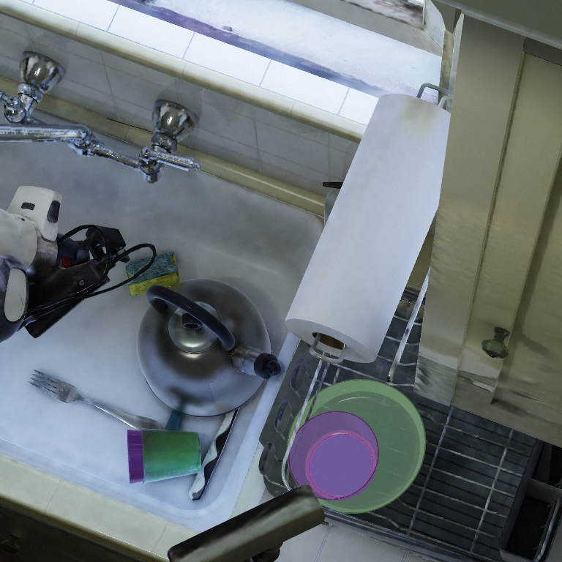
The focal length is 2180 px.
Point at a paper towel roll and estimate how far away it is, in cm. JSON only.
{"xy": [350, 271], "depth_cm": 237.2}
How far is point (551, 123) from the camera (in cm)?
170.0
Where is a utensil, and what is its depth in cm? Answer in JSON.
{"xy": [212, 456], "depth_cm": 313.8}
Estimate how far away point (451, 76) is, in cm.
252.4
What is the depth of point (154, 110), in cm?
296.6
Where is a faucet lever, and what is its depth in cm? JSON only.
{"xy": [145, 156], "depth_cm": 289.6}
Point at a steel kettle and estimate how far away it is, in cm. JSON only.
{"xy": [211, 394], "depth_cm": 307.8}
